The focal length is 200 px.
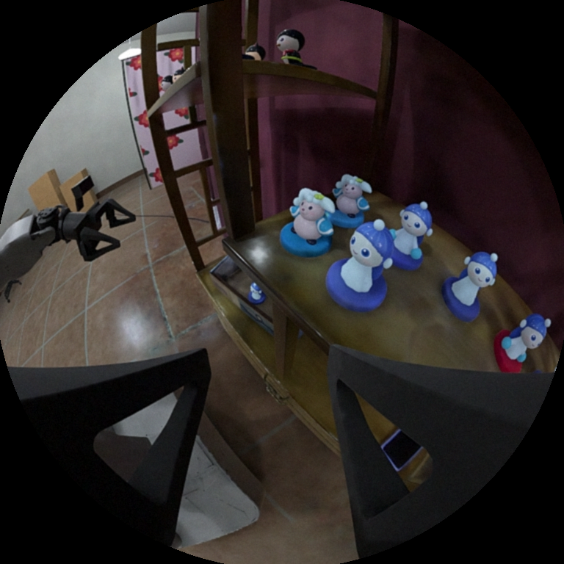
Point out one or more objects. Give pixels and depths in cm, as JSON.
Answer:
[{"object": "blue hatted figurine", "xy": [365, 268], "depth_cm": 11.3}, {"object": "lamb figurine", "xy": [311, 241], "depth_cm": 15.1}]

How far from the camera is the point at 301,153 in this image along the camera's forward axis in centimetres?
40.0

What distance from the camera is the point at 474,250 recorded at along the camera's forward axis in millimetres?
191

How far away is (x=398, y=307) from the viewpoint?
12.4cm

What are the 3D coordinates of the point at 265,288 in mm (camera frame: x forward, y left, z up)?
(143, 12, -5)

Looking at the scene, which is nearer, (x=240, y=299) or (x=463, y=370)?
(x=463, y=370)

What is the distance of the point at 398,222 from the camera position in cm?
19.5

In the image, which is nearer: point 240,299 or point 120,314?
point 240,299

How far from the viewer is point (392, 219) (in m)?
0.198

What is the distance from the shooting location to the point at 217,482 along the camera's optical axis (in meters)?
0.288

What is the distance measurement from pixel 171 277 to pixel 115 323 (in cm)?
44.3

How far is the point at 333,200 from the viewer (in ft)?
0.727

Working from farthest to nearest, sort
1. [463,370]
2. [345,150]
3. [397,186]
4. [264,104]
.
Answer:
[264,104] > [345,150] > [397,186] > [463,370]

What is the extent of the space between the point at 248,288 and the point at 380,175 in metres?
0.401

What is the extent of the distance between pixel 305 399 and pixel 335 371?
0.342 m

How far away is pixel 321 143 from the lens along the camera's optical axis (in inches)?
12.95

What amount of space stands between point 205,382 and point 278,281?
0.086 m

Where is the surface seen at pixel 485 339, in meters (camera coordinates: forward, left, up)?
(0.098, -0.171, -0.048)
